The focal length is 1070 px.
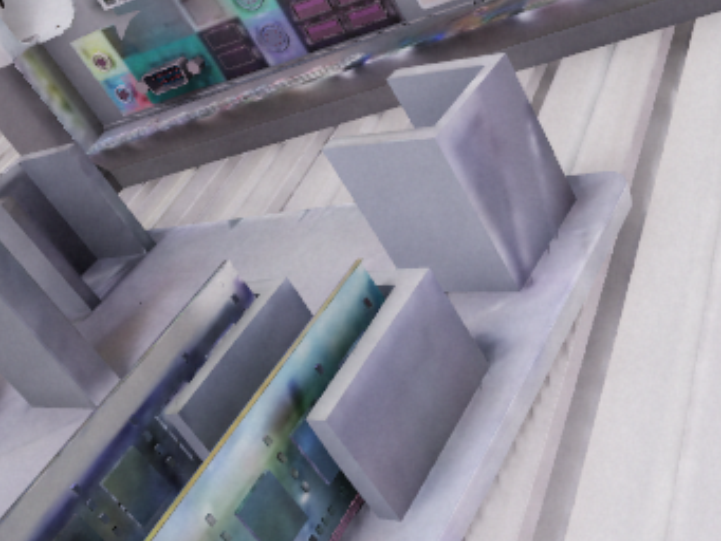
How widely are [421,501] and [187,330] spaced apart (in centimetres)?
5.4

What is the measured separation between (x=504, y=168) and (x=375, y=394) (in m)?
0.057

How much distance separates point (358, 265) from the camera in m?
0.180

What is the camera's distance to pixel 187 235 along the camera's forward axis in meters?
0.318

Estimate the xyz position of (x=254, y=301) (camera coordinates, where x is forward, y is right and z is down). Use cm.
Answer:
(20.6, -2.0, 0.6)

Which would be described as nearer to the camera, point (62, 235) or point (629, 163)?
point (629, 163)

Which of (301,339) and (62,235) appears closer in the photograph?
(301,339)

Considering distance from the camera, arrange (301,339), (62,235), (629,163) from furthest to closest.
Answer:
(62,235) → (629,163) → (301,339)

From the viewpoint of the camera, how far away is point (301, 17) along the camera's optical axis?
1.101 feet

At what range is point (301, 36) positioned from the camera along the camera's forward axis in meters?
0.341

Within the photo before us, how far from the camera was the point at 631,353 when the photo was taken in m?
0.185

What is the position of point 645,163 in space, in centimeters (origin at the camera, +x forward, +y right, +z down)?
(25.1, 6.9, -2.6)

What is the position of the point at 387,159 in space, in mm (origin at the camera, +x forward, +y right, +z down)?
(199, 5, -21)

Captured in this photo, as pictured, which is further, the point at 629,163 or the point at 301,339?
the point at 629,163

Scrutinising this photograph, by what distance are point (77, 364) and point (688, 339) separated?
0.144 metres

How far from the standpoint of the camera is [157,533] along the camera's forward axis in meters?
0.150

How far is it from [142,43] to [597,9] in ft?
0.532

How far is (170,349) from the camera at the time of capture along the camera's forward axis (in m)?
0.194

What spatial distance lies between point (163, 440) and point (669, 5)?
17.3 cm

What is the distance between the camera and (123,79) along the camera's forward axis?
0.382 metres

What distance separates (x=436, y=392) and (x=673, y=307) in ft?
0.152

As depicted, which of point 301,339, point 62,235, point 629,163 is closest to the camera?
point 301,339

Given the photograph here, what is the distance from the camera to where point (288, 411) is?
0.553ft
